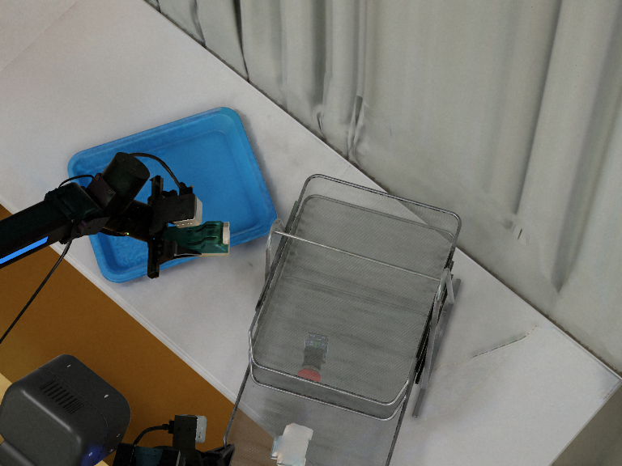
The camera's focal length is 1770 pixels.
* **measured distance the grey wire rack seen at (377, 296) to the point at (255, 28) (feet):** 1.7
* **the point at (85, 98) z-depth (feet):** 10.4
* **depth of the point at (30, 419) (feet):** 8.1
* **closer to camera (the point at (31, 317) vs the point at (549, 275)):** point at (549, 275)
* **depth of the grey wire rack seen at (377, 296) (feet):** 9.3
